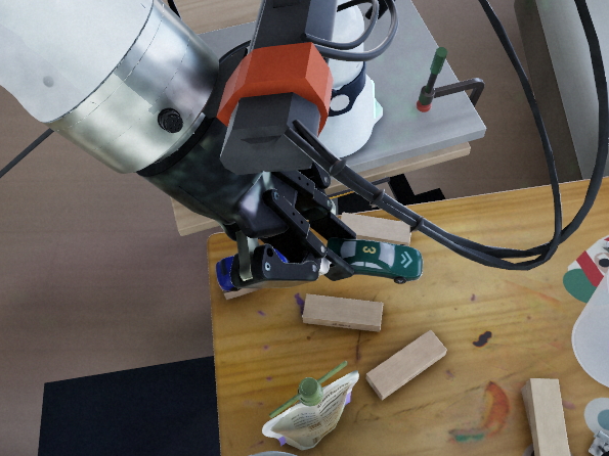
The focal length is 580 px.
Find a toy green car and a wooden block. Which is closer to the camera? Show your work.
Toy green car: at (385, 255), depth ~ 43.9 cm
Wooden block: at (367, 318), depth ~ 54.9 cm
Depths: 43.9 < 54.9
Closer to the camera: toy green car
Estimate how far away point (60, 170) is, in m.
1.879
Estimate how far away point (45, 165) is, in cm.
188.9
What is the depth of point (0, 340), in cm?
158.3
